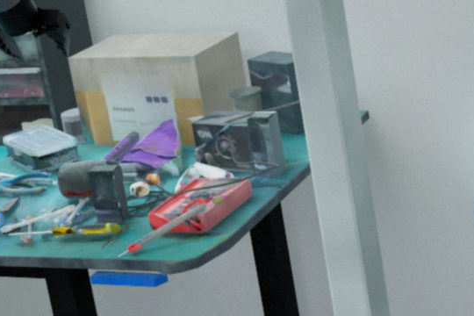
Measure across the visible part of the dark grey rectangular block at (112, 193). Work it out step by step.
Real size ≈ 5.4 cm
Edge pixels: (92, 197), (124, 191)
Size in the image = √((124 - 92)² + (197 - 191)²) = 33 px
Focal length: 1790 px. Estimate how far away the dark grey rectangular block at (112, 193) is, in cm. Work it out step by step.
Depth = focal length × real size / size in the image = 1790 × 5.4 / 33 = 292.9 cm
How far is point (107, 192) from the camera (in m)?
2.929
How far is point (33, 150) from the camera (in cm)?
324.8
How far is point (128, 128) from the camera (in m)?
3.362
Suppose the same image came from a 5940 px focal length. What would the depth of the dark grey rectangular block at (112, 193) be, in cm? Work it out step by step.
Depth = focal length × real size / size in the image = 5940 × 5.4 / 33 = 972.0 cm
